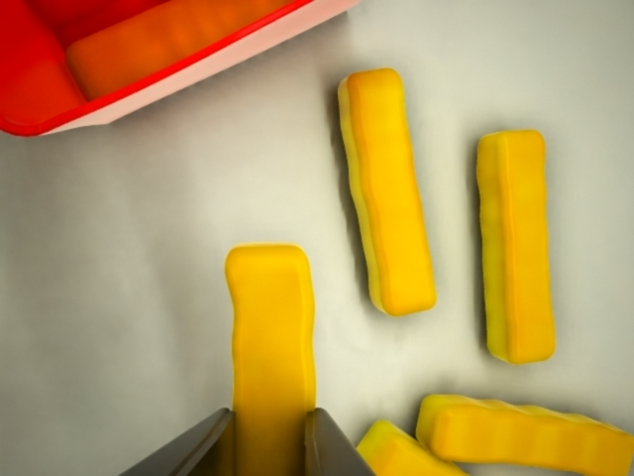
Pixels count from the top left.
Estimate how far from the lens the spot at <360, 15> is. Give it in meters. 0.148m.
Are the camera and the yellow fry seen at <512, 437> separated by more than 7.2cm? yes
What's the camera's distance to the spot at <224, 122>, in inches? About 5.6in.
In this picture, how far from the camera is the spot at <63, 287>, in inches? Roughly 5.4in from the viewpoint.
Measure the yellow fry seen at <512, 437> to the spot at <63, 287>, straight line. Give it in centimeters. I'd say 10.2cm.
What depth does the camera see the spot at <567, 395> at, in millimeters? Approximately 164mm.
